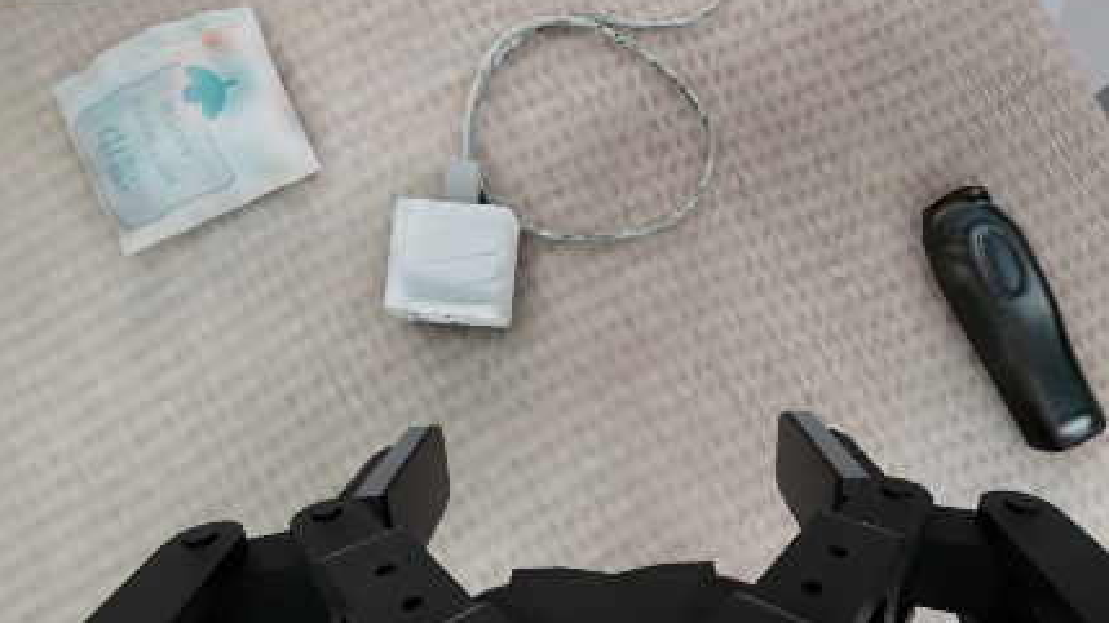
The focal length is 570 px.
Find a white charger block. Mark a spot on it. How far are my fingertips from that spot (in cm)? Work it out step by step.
Where the fingertips would meet: at (611, 442), depth: about 15.3 cm
White charger block: at (435, 264), depth: about 24.6 cm
Forward = object depth - fingertip depth = 24.6 - 15.3 = 9.3 cm
Right of the fingertips: about -7.7 cm
Down from the fingertips: about -6.6 cm
Total distance = sqrt(forward^2 + right^2 + down^2) = sqrt(9.3^2 + (-7.7)^2 + (-6.6)^2) = 13.8 cm
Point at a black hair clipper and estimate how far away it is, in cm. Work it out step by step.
Pixel: (975, 259)
Edges: (948, 193), (1075, 447)
Size in pixels = sqrt((1075 - 948)^2 + (447 - 193)^2) = 284 px
Physical size: about 12.7 cm
Distance from the camera = focal length * physical size / size in pixels = 570 * 12.7 / 284 = 25.5 cm
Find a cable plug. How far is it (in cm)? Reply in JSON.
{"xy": [466, 190], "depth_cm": 25.9}
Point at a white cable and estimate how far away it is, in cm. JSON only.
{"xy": [487, 68], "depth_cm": 26.7}
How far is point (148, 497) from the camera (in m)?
0.264
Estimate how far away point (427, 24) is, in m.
0.281
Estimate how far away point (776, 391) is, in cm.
27.3
